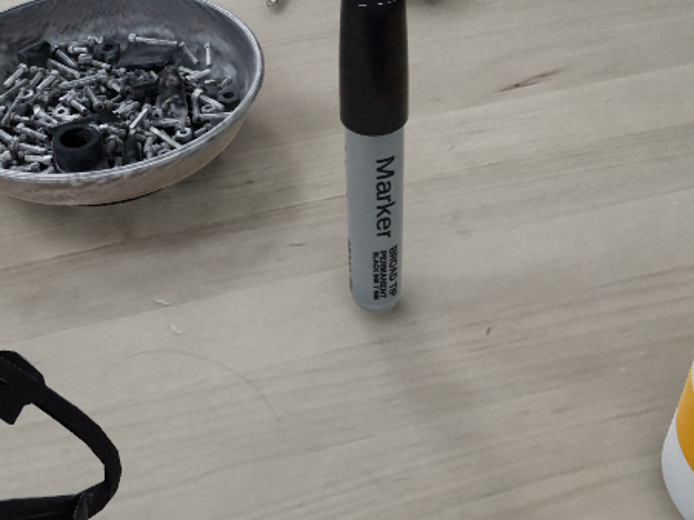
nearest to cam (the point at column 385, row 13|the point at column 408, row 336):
point at column 385, row 13
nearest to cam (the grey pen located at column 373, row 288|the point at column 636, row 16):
grey pen located at column 373, row 288
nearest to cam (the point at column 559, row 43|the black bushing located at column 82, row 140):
black bushing located at column 82, row 140
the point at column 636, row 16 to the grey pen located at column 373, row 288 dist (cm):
25.6
